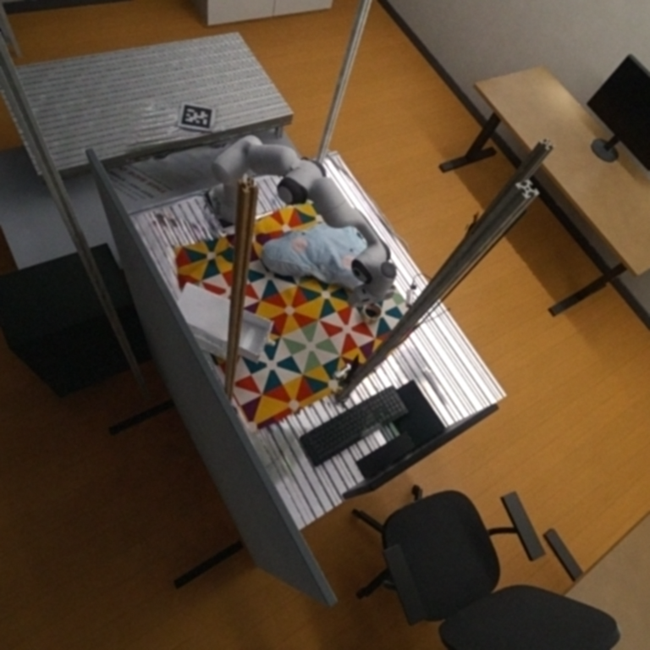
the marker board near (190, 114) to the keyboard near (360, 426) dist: 1.88 metres.
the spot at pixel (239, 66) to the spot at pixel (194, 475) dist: 2.35 metres.
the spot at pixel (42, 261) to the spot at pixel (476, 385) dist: 2.12 metres.
